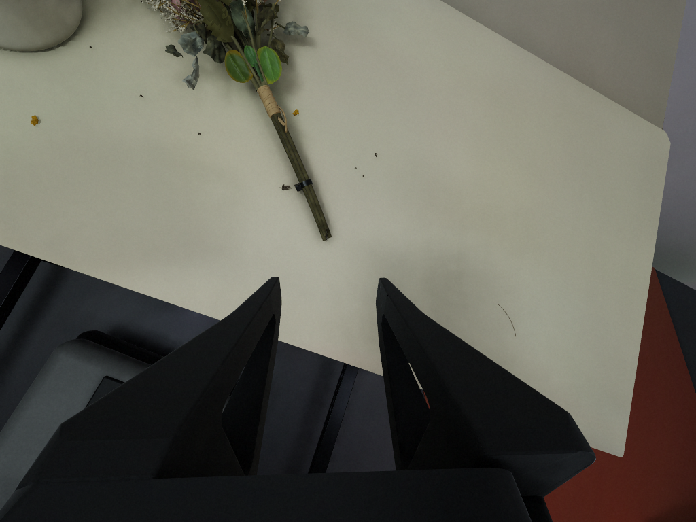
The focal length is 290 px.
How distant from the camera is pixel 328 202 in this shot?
25.7 centimetres

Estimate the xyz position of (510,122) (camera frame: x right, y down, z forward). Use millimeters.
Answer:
(175, -149, 316)

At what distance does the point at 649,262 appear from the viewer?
0.333 meters

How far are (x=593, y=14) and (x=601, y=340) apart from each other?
1.328ft

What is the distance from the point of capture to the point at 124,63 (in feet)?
0.770

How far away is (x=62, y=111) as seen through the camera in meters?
0.220

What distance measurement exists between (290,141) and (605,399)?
389 millimetres

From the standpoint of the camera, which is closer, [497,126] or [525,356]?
[525,356]

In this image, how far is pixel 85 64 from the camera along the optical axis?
22.8cm

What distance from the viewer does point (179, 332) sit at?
915 mm

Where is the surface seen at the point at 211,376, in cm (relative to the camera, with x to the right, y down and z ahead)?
(-2.6, 2.2, 5.7)

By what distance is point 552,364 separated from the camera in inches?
11.23

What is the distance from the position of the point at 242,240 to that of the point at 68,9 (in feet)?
0.696

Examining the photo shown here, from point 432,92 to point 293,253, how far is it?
0.218 meters

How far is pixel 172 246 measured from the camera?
0.735 ft

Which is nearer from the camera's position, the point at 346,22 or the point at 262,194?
the point at 262,194

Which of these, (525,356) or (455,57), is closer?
(525,356)
